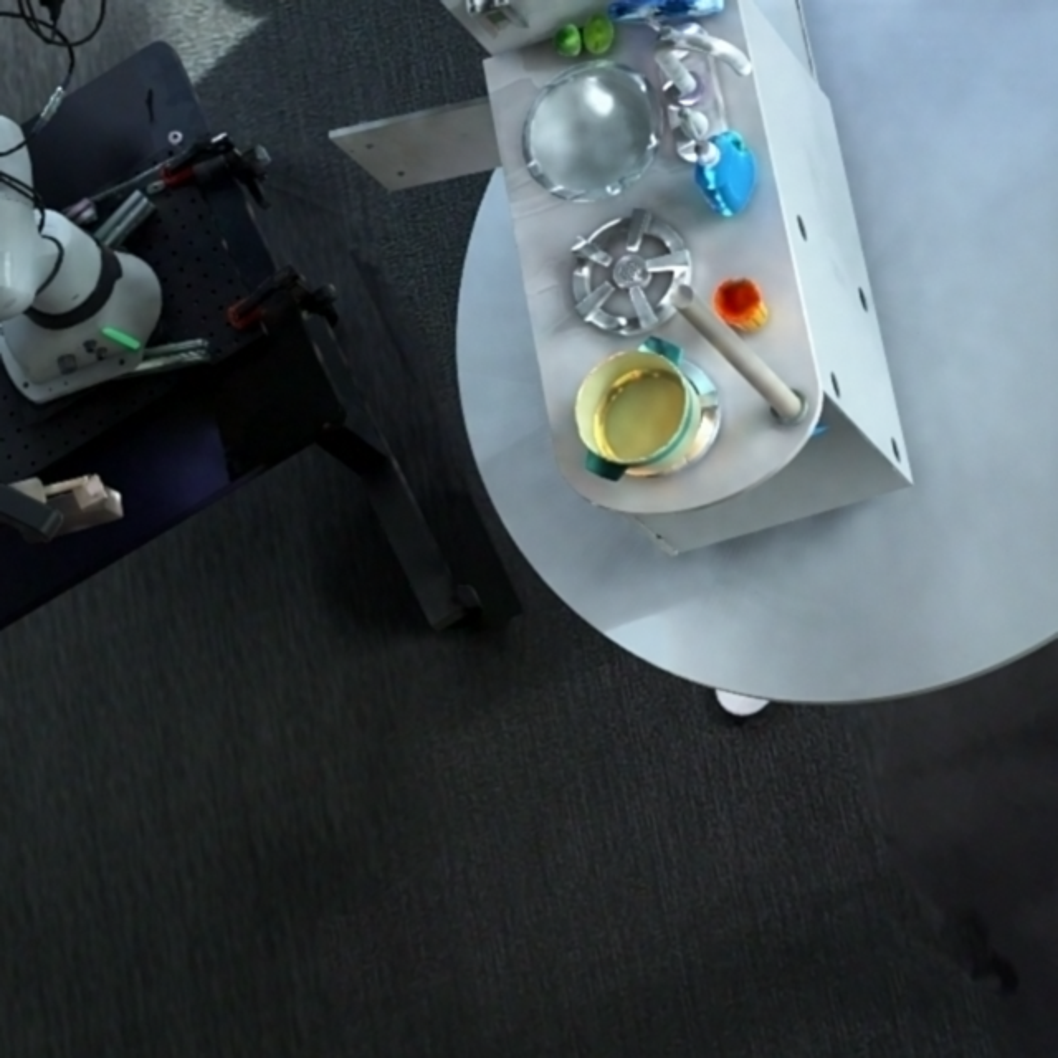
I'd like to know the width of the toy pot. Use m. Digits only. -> 0.13
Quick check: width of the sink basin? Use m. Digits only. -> 0.17
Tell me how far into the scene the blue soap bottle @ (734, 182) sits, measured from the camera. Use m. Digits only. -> 4.20
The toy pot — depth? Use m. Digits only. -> 4.21
